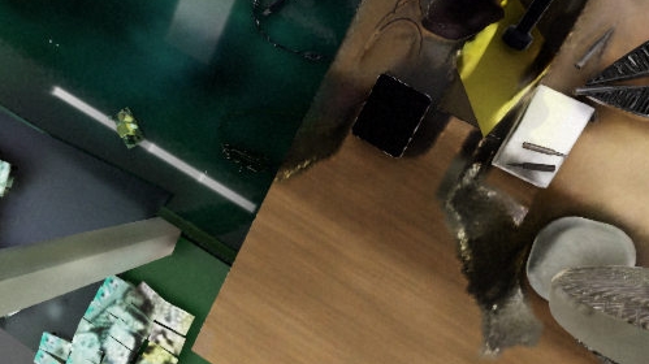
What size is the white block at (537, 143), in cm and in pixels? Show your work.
Actual size ≈ 8.7 cm
Edge pixels: (518, 176), (566, 96)
Size in pixels = sqrt((566 - 518)^2 + (176 - 96)^2) = 93 px
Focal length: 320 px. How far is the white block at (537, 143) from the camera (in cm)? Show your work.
Depth = focal length * actual size / size in pixels = 320 * 8.7 / 93 = 29.9 cm
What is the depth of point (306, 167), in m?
0.373
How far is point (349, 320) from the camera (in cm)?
38.5
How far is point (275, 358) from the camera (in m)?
0.409
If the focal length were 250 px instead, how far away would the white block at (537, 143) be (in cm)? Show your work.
Depth = focal length * actual size / size in pixels = 250 * 8.7 / 93 = 23.4 cm
